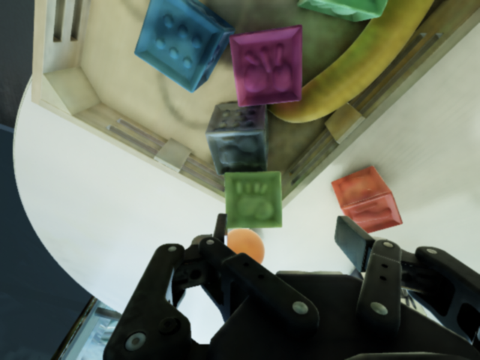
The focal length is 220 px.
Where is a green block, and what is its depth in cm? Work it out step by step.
Position in the image: (259, 190)
Edges: (252, 171), (254, 227)
Size in pixels = √((254 − 252)² + (227 − 171)²) = 56 px
True size ≈ 5.3 cm
Distance = focal length × true size ÷ size in pixels = 220 × 5.3 ÷ 56 = 20.8 cm
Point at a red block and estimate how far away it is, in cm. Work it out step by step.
Position in the image: (379, 206)
Edges: (355, 172), (378, 230)
Size in pixels = √((378 − 355)² + (230 − 172)²) = 62 px
True size ≈ 7.6 cm
Distance = focal length × true size ÷ size in pixels = 220 × 7.6 ÷ 62 = 27.0 cm
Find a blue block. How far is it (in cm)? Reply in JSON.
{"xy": [185, 36], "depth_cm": 16.8}
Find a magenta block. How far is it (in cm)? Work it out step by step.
Position in the image: (279, 58)
Edges: (233, 71), (302, 62)
Size in pixels = √((302 − 233)² + (71 − 62)²) = 70 px
True size ≈ 5.4 cm
Distance = focal length × true size ÷ size in pixels = 220 × 5.4 ÷ 70 = 17.0 cm
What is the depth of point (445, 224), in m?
0.319
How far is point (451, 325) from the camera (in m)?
0.094
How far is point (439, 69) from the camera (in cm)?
21.2
